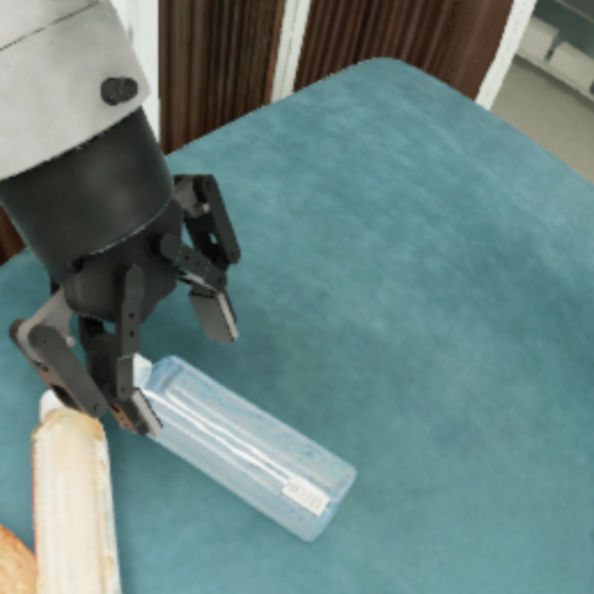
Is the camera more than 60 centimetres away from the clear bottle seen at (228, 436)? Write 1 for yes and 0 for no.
0

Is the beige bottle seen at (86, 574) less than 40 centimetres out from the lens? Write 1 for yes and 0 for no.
1

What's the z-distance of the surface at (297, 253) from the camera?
That's 49.7 centimetres.

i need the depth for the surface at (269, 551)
Roughly 32.4 centimetres.

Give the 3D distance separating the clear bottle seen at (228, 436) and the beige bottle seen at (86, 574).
I get 11.9 centimetres.

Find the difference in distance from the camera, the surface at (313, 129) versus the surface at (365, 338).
The surface at (313, 129) is 18.8 centimetres farther back.

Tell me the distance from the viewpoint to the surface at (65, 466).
Depth: 28.7 centimetres.

